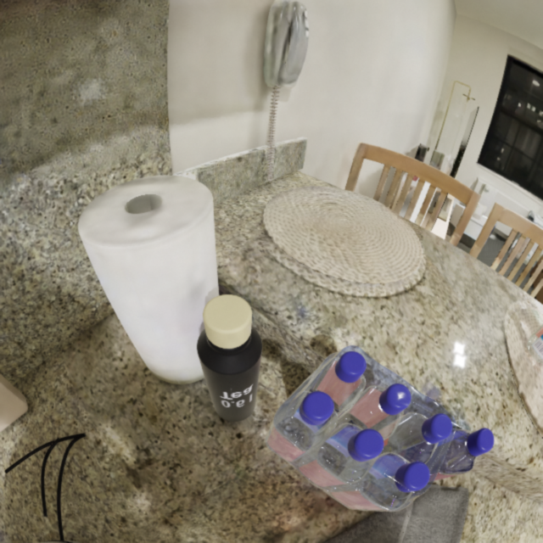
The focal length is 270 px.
<question>depth of the paper towel roll at pixel (164, 252)
Roughly is fine. Use a full sentence.</question>
<answer>The camera is separated from the paper towel roll at pixel (164, 252) by 9 in.</answer>
<question>The wall phone handset at pixel (289, 69) is how far from the camera? Roughly is fine. Use a full sentence.</question>
<answer>By my estimate, the wall phone handset at pixel (289, 69) is 18 in from the camera.</answer>
<question>Which has the lower depth value, the wooden chair at pixel (389, 158) or pixel (86, 475)? Use a full sentence.</question>
<answer>Checking the wooden chair at pixel (389, 158) against pixel (86, 475), the one with less depth is pixel (86, 475).</answer>
<question>How far would I have to move to get from the wooden chair at pixel (389, 158) to the wall phone handset at pixel (289, 69) in a straight line? Roughly is fine. Use a full sentence.</question>
<answer>The estimated distance from the wall phone handset at pixel (289, 69) to the wooden chair at pixel (389, 158) is 21 in.</answer>
<question>In terms of distance to the camera, which is greater: the dark bottle at pixel (235, 364) or pixel (64, 268)? Use a full sentence.</question>
<answer>Depth comparison of the dark bottle at pixel (235, 364) and pixel (64, 268): the farther is pixel (64, 268).</answer>
